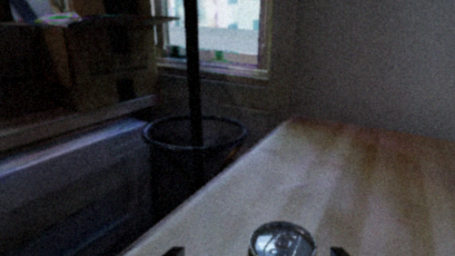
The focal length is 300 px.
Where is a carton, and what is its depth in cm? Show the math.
Pixel: (119, 65)
Opposite edges: (39, 50), (154, 28)
Apparent span = √((154 − 39)² + (50 − 28)²) = 117 px
Actual span ≈ 38.3 cm
Depth = focal length × actual span / apparent span = 300 × 38.3 / 117 = 98.2 cm
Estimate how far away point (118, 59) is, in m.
1.042
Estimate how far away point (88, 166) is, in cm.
91.2
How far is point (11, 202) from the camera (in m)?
0.738
